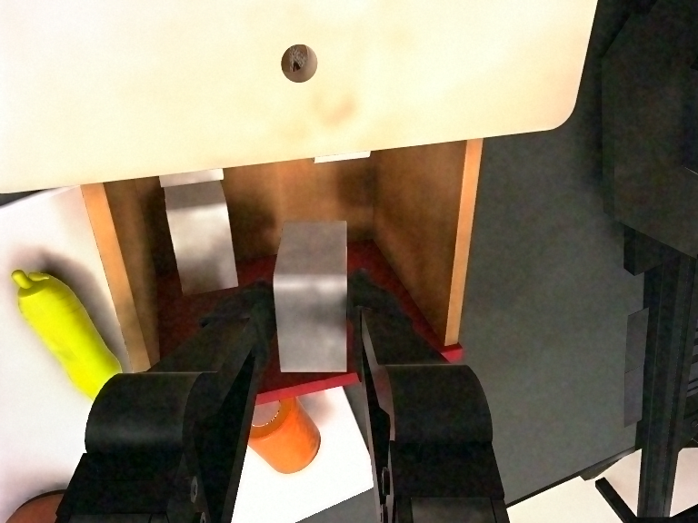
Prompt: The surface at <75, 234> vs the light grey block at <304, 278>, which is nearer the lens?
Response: the light grey block at <304, 278>

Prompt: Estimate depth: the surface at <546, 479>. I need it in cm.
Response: 47.2cm

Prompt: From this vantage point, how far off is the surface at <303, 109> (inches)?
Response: 5.3in

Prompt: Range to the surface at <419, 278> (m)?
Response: 0.224m

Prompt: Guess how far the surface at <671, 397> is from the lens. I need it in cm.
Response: 42.7cm

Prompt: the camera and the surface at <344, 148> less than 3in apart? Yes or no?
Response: no

